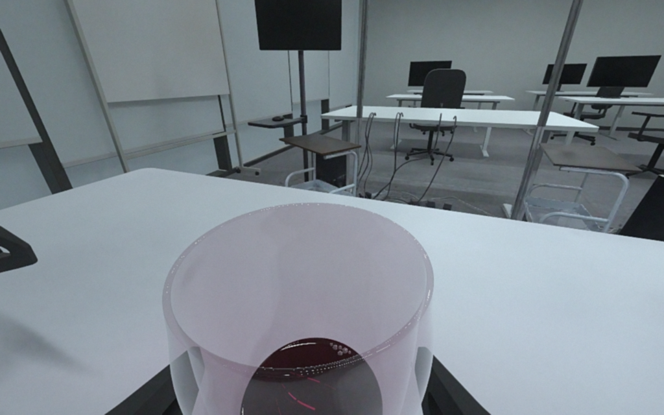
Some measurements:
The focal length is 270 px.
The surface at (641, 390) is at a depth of 9.0 in.
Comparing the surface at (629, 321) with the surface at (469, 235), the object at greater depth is the surface at (469, 235).
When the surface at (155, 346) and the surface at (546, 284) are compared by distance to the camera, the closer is the surface at (155, 346).
